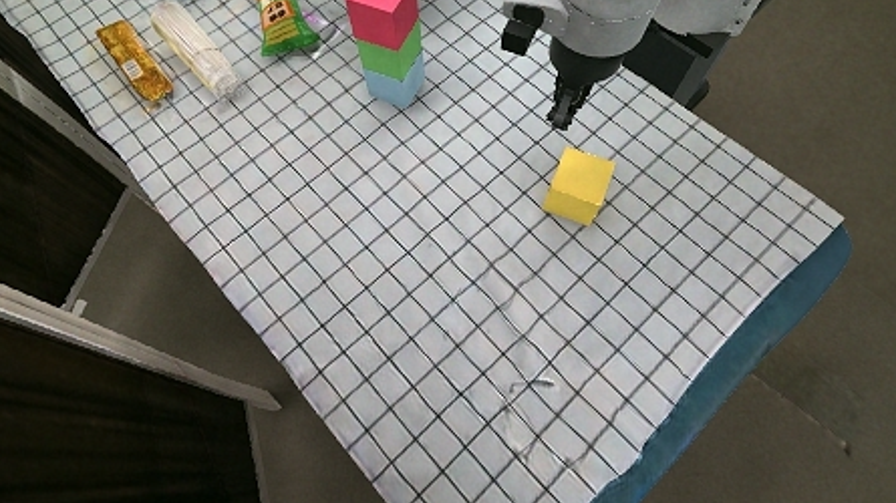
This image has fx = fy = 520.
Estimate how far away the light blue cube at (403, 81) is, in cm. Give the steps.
Actual span ~ 9.8 cm
Opposite edges: (368, 94), (424, 74)
Span in pixels = sqrt((424 - 368)**2 + (94 - 74)**2) = 59 px
Depth = focal length * actual span / span in pixels = 520 * 9.8 / 59 = 86.4 cm
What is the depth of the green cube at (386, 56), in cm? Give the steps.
Actual span ~ 9.2 cm
Opposite edges: (362, 64), (420, 45)
Span in pixels = sqrt((420 - 362)**2 + (64 - 45)**2) = 61 px
Depth = focal length * actual span / span in pixels = 520 * 9.2 / 61 = 78.4 cm
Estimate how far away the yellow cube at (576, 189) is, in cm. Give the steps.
Actual span ~ 9.8 cm
Opposite edges: (567, 219), (589, 153)
Span in pixels = sqrt((589 - 567)**2 + (219 - 153)**2) = 70 px
Depth = focal length * actual span / span in pixels = 520 * 9.8 / 70 = 72.8 cm
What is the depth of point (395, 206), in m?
0.773
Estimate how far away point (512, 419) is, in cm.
63.5
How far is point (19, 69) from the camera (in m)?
1.088
